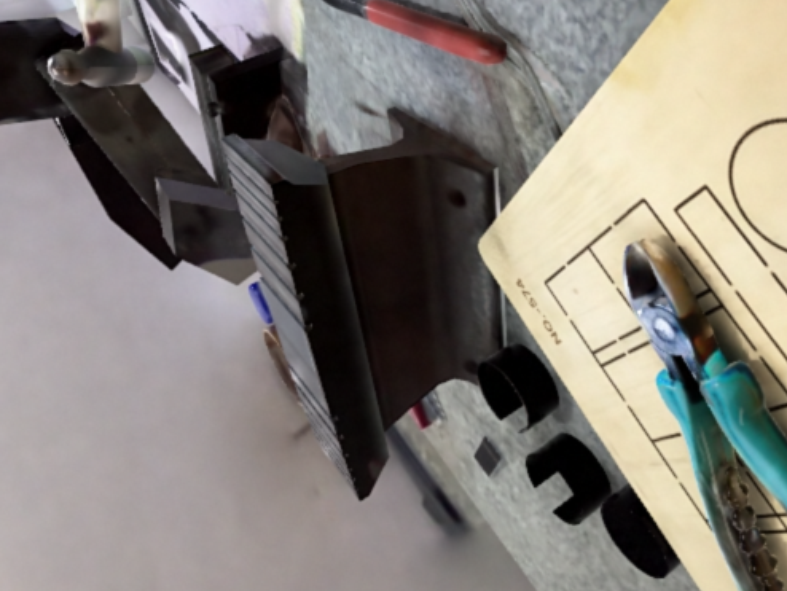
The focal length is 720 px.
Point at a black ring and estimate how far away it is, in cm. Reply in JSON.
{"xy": [509, 375], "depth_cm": 40.4}
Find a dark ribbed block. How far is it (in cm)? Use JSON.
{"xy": [399, 247], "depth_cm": 40.6}
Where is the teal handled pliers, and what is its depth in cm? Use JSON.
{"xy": [711, 397], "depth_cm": 24.6}
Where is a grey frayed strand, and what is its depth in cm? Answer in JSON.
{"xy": [462, 2], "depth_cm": 31.8}
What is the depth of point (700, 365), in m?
0.25
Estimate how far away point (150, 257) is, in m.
0.80
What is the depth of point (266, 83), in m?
0.58
